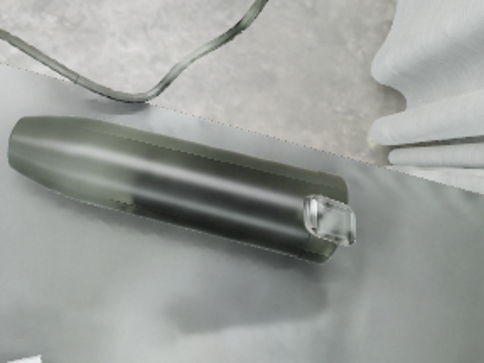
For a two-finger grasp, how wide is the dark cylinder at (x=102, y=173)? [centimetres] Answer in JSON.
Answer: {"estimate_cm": 3.8}
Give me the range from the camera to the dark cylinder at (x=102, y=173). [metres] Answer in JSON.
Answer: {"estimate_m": 0.247}
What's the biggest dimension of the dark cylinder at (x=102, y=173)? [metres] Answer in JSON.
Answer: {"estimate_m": 0.149}
